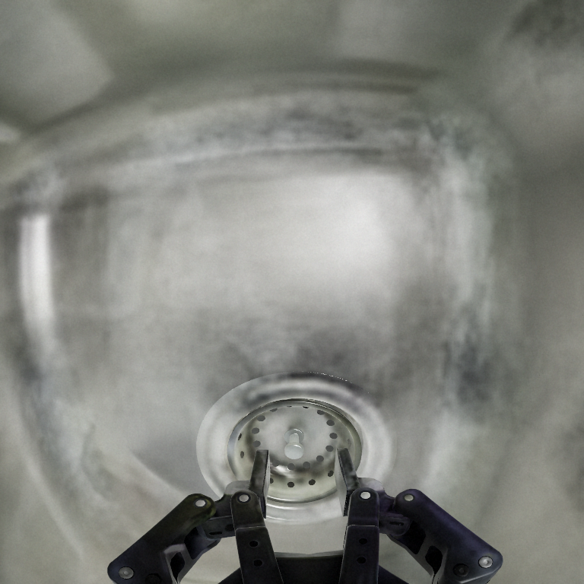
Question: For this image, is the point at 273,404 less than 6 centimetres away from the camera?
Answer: no

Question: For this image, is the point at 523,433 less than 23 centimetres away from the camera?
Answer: yes

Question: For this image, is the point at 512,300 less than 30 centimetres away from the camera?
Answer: yes

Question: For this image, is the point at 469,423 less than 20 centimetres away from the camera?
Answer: yes

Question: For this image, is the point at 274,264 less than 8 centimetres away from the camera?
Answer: no

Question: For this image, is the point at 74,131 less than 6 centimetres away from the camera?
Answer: no

